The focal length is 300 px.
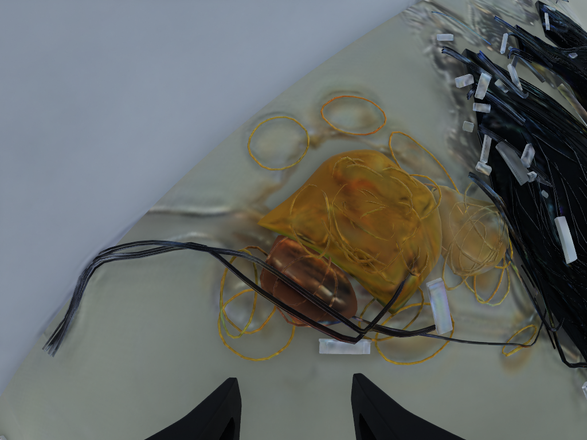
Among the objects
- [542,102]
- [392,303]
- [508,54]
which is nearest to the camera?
[392,303]

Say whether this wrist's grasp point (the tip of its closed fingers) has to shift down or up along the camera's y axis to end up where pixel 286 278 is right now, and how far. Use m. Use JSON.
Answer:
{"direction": "up", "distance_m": 0.030}

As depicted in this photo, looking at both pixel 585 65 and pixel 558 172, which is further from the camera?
pixel 585 65

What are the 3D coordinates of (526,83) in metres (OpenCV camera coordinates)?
(0.207, -0.121, 0.192)

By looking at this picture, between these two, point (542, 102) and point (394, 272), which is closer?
point (394, 272)

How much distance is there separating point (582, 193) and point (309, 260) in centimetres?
20.9

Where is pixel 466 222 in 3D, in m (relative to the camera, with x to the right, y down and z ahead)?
(0.110, 0.002, 0.170)

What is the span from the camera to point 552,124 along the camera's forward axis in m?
0.17

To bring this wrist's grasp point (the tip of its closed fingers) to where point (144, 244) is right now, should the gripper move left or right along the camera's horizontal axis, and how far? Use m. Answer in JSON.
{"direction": "left", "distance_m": 0.091}

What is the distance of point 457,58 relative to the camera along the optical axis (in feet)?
0.62

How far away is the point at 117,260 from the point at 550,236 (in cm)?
29.5

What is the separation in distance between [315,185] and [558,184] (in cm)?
18.0

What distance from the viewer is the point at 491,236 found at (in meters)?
0.16

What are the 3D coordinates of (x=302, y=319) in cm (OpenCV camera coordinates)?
(0.5, 5.1, 14.8)

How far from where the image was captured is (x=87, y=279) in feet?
0.54

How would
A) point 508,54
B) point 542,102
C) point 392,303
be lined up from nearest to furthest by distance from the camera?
point 392,303 → point 542,102 → point 508,54

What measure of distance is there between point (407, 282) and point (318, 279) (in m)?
0.05

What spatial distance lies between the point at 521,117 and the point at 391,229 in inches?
5.40

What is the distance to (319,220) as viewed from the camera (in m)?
0.16

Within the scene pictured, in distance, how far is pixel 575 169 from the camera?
0.15 m

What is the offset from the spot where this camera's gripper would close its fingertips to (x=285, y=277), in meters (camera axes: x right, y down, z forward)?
(-0.005, -0.031, 0.059)

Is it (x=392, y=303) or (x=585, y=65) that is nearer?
(x=392, y=303)

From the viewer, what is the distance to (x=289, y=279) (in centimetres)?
15.5

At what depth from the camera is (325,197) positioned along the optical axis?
163mm

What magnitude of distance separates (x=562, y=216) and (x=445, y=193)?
0.322 feet

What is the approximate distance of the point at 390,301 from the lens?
151mm

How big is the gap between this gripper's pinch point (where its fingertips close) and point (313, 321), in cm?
5.3
